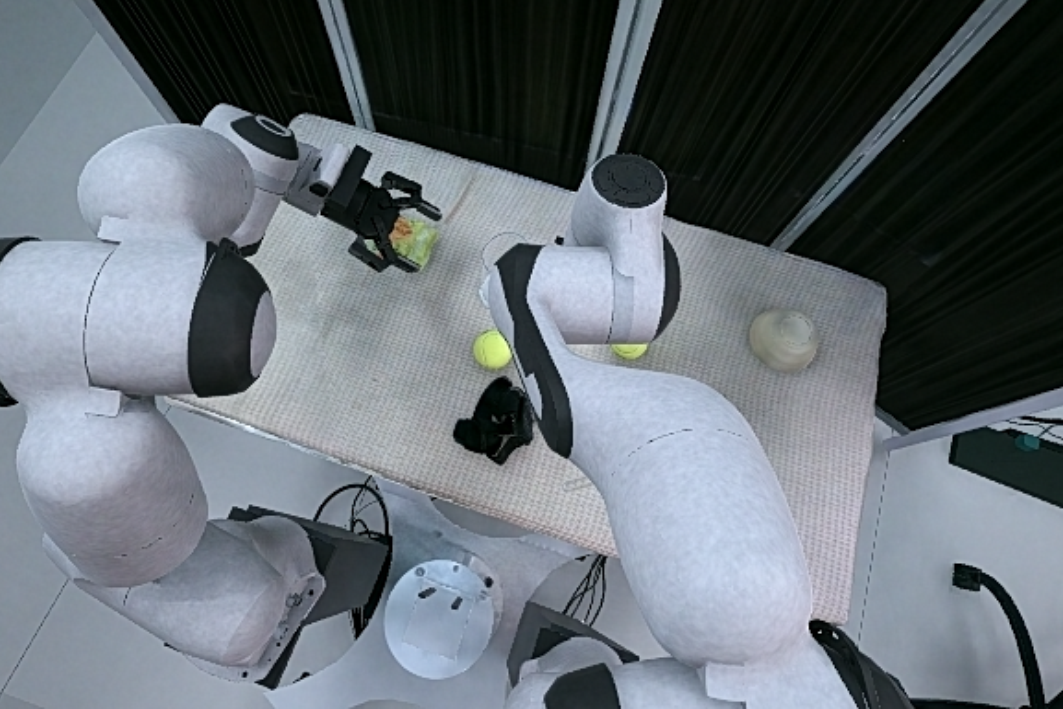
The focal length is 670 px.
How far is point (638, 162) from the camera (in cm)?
62.9
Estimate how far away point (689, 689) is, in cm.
35.8
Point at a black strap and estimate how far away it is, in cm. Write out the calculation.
Position in the image: (514, 404)
Edges: (476, 405), (522, 445)
Size in pixels = √((522 − 476)² + (445 − 405)²) = 61 px
True size ≈ 10.1 cm
Depth = focal length × true size ÷ size in pixels = 670 × 10.1 ÷ 61 = 110.9 cm
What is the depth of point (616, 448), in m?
0.433
